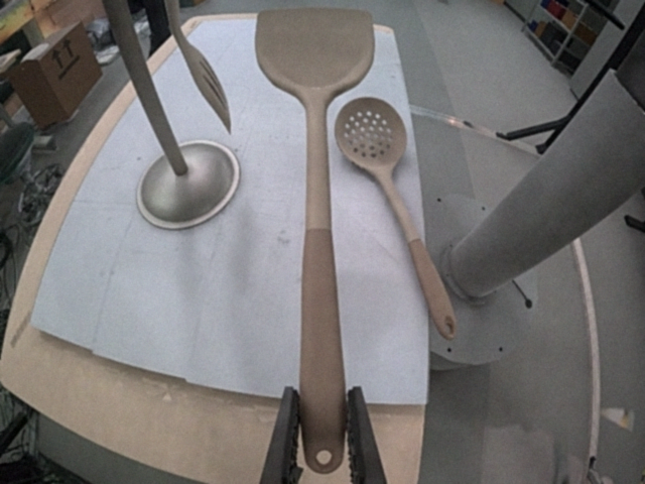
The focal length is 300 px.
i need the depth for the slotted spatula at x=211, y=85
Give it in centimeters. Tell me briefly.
Roughly 23.5 centimeters.
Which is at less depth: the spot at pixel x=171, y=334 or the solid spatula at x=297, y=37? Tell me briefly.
That would be the solid spatula at x=297, y=37.
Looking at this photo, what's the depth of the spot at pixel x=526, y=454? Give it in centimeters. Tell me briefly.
72.4 centimeters or so.
